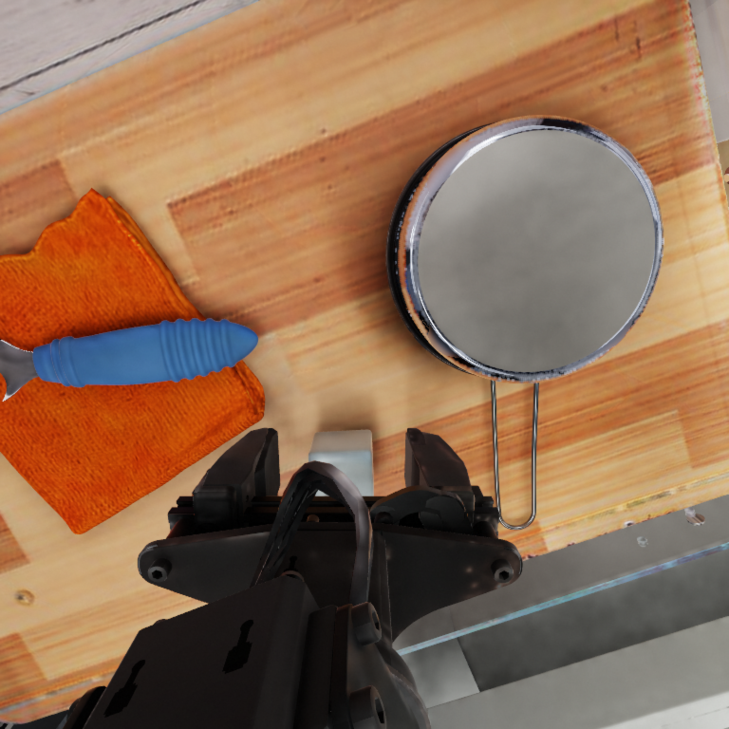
nearer item, the spot at x=480, y=379 vs the silver metal pan at x=507, y=250: The silver metal pan at x=507, y=250.
depth at the spot at x=179, y=48: 17.1 cm.
3D dist the spoon at x=183, y=359 to the silver metal pan at x=507, y=250: 12.3 cm.
range the spot at x=517, y=28 to the spot at x=705, y=186: 9.3 cm.
the spoon at x=183, y=359 camera range: 17.8 cm.
range to the spot at x=705, y=186: 18.1 cm.
spatial distance the spot at x=322, y=270 to the spot at x=480, y=379: 8.0 cm.
farther from viewpoint the spot at x=99, y=667 vs the spot at x=517, y=28: The spot at x=99, y=667.
